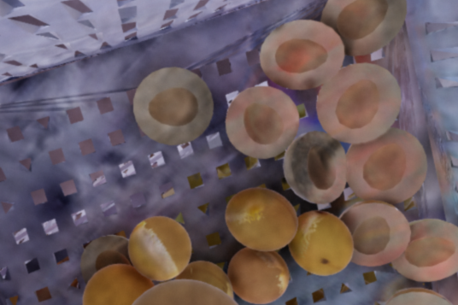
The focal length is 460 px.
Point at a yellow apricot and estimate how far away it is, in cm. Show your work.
Position in the image: (158, 242)
Edges: (159, 216), (159, 280)
Size in the image = 280 - 216 = 64 px
True size ≈ 3.7 cm
Depth = focal length · true size / size in the image = 460 · 3.7 / 64 = 26.6 cm
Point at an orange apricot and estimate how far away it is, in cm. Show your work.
Position in the image: (252, 272)
Edges: (227, 272), (288, 280)
Size in the image = √((288 - 227)² + (280 - 272)²) = 62 px
True size ≈ 3.8 cm
Depth = focal length · true size / size in the image = 460 · 3.8 / 62 = 28.2 cm
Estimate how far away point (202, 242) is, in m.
0.310
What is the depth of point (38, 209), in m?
0.299
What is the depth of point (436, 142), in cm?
30.7
